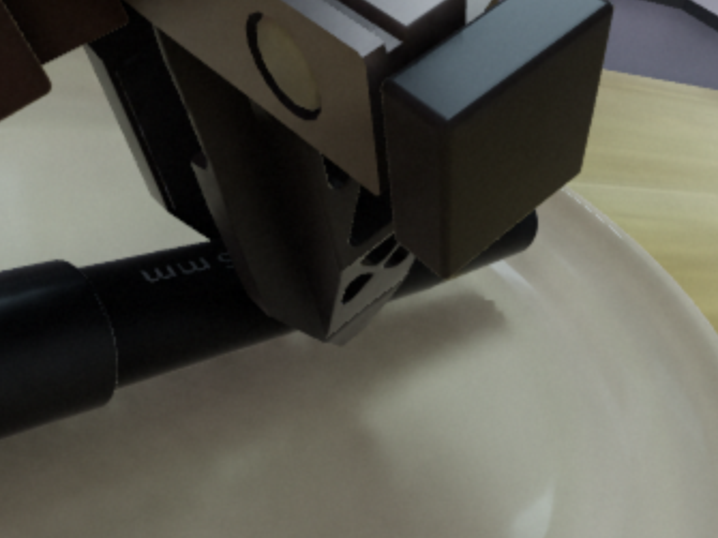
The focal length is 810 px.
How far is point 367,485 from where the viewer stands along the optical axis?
4.70 inches

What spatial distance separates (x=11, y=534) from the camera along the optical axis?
0.096 meters

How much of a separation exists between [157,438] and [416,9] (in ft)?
0.306

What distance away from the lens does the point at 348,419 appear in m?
0.131

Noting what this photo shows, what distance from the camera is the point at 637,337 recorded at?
162mm

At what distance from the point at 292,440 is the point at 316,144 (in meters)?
0.086

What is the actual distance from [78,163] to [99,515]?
93 millimetres

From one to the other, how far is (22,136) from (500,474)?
0.123 metres

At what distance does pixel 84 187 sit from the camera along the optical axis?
0.167 meters

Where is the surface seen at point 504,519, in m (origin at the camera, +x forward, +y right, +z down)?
(0.121, 0.023, 0.039)

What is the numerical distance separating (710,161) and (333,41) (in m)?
0.317

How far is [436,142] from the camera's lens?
0.114 ft

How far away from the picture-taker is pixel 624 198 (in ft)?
0.854

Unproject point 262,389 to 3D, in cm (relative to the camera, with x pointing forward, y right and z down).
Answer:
(13.1, -1.6, 2.0)

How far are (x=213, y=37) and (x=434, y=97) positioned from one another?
0.056ft

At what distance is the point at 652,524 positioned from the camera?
0.121 meters

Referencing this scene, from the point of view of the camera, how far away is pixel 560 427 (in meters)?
0.145

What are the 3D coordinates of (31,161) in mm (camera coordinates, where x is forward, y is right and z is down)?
(169, -67, -21)
